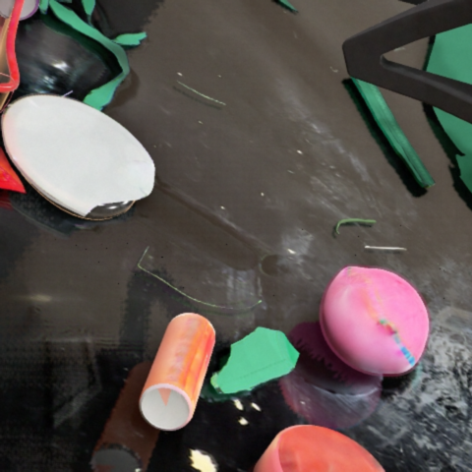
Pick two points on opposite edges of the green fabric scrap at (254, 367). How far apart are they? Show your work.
True size ≈ 1.8 cm
Opposite edges: (237, 342), (264, 382)
Apparent size = √((264 - 237)² + (382 - 342)²) = 48 px
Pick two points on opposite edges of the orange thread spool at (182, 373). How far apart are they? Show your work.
True size ≈ 1.9 cm
Opposite edges: (153, 363), (203, 380)
Apparent size = √((203 - 153)² + (380 - 363)²) = 53 px
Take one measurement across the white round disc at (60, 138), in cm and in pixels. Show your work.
True size ≈ 6.0 cm
Opposite edges: (19, 97), (129, 207)
Apparent size = √((129 - 19)² + (207 - 97)²) = 156 px
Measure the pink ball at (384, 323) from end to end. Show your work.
True size ≈ 4.4 cm
Opposite edges: (320, 302), (429, 338)
Apparent size = √((429 - 320)² + (338 - 302)²) = 115 px
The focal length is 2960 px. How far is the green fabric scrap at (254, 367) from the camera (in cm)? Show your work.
Depth = focal length × true size / apparent size = 2960 × 1.8 / 48 = 111.0 cm
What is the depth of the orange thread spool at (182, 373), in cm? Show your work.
Depth = focal length × true size / apparent size = 2960 × 1.9 / 53 = 106.1 cm
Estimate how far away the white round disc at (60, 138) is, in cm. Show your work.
Depth = focal length × true size / apparent size = 2960 × 6.0 / 156 = 113.8 cm
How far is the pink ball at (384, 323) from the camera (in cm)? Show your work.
Depth = focal length × true size / apparent size = 2960 × 4.4 / 115 = 113.3 cm
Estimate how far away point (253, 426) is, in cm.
107.7
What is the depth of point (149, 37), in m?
1.215
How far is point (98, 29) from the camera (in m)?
1.198
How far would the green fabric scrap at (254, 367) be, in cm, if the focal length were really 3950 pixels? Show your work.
Depth = focal length × true size / apparent size = 3950 × 1.8 / 48 = 148.1 cm
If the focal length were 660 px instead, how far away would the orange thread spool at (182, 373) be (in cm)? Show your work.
Depth = focal length × true size / apparent size = 660 × 1.9 / 53 = 23.7 cm
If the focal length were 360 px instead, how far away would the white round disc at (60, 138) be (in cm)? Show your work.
Depth = focal length × true size / apparent size = 360 × 6.0 / 156 = 13.8 cm
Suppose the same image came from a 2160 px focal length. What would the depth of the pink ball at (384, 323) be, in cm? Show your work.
Depth = focal length × true size / apparent size = 2160 × 4.4 / 115 = 82.6 cm
